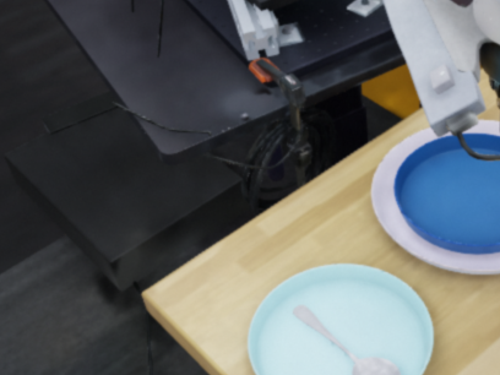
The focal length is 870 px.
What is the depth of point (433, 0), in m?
0.665
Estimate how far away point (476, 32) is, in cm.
65.2
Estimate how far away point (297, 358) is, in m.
0.865
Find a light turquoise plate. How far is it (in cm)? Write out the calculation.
Pixel: (395, 314)
Edges: (247, 343), (433, 343)
Size in pixels = 433 - 247 = 186 px
Physical size ≈ 18.6 cm
Depth = focal length × physical size / size in pixels = 870 × 18.6 / 186 = 87.0 cm
